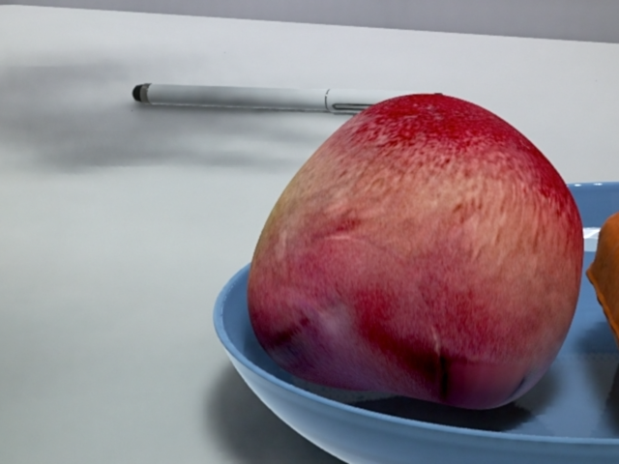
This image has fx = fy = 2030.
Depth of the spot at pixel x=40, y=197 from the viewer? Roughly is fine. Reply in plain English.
Along the camera's viewing axis, the spot at pixel x=40, y=197 is 72cm out.
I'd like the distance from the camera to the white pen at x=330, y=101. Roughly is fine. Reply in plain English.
The white pen at x=330, y=101 appears at a camera distance of 82cm.
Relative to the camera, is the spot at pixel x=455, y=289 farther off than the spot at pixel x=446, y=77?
no
